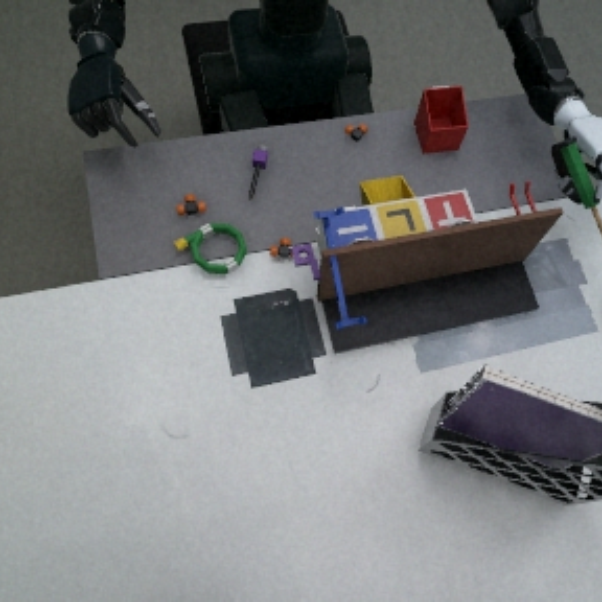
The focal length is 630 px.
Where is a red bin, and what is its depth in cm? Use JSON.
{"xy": [433, 113], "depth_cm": 118.3}
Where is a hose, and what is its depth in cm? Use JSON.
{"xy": [207, 230], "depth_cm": 103.2}
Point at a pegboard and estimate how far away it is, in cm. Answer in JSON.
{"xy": [442, 279], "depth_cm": 107.3}
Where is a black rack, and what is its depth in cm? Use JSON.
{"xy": [433, 442], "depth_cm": 88.3}
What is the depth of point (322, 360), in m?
1.004
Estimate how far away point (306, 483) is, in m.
0.931
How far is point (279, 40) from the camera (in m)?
1.274
